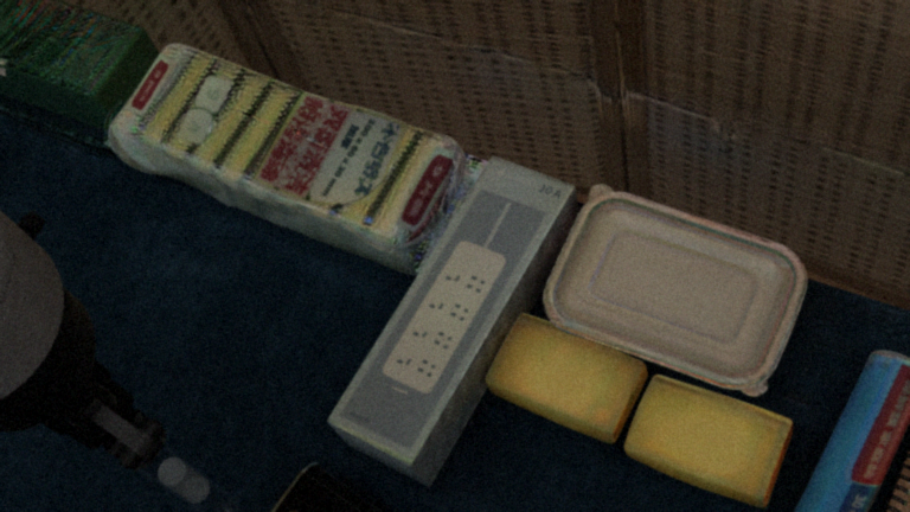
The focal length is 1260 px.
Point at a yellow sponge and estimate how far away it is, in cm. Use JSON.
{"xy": [666, 420], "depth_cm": 93.7}
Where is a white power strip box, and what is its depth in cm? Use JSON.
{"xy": [448, 304], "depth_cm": 97.8}
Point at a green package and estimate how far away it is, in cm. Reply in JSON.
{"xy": [15, 84], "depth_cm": 118.4}
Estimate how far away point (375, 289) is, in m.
1.071
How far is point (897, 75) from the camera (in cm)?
134.3
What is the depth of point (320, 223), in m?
1.080
